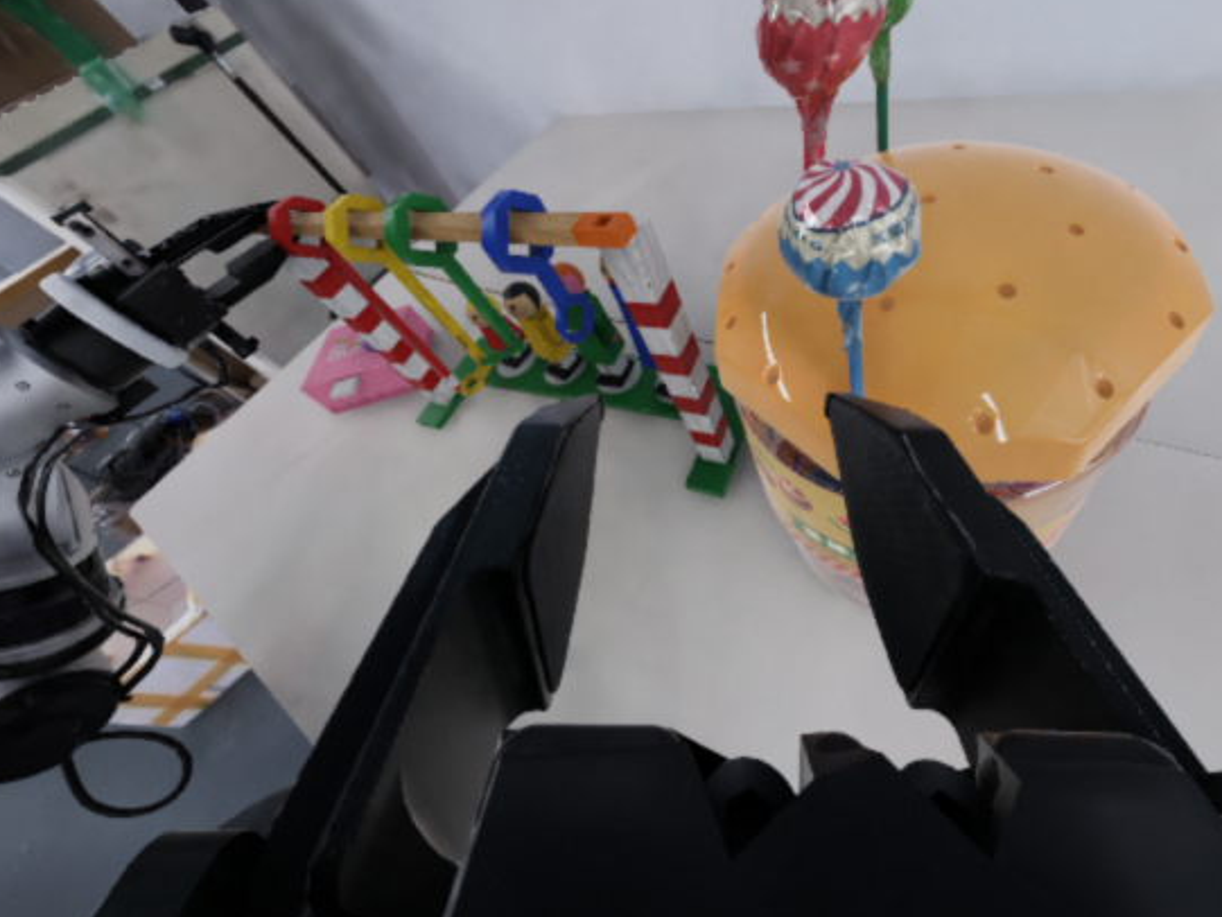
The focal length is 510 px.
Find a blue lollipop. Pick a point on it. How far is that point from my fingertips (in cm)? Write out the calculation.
Where the fingertips would meet: pixel (716, 403), depth ≈ 10.4 cm
Blue lollipop: pixel (827, 247), depth ≈ 9.0 cm
Forward = object depth - fingertip depth = 9.0 - 10.4 = -1.4 cm
Right of the fingertips ≈ 1.9 cm
Down from the fingertips ≈ -2.8 cm
Straight-line distance = √(forward² + right² + down²) = √((-1.4)² + 1.9² + (-2.8)²) = 3.7 cm
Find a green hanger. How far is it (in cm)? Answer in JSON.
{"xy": [475, 294], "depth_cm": 29.7}
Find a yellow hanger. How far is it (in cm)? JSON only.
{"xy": [335, 231], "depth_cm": 27.6}
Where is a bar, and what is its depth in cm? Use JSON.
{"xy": [586, 226], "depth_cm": 20.6}
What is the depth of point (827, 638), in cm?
29.6
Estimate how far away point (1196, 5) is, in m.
0.451
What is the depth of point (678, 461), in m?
0.399
